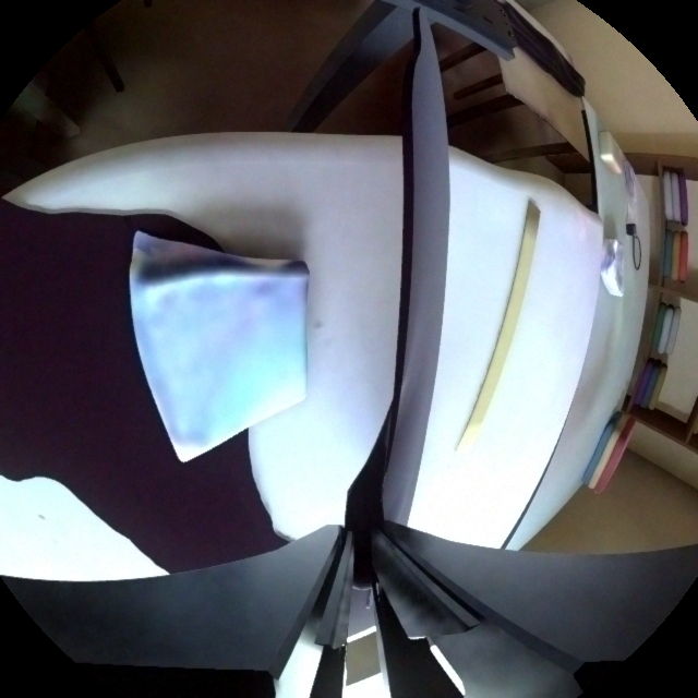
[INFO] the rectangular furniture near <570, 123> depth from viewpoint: 51 centimeters
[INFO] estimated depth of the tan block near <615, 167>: 32 centimeters
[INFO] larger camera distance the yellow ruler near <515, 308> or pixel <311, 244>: the yellow ruler near <515, 308>
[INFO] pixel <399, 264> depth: 18 centimeters
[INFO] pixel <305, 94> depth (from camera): 32 centimeters
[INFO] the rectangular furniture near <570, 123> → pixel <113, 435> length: 120 centimeters
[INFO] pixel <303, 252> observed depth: 15 centimeters
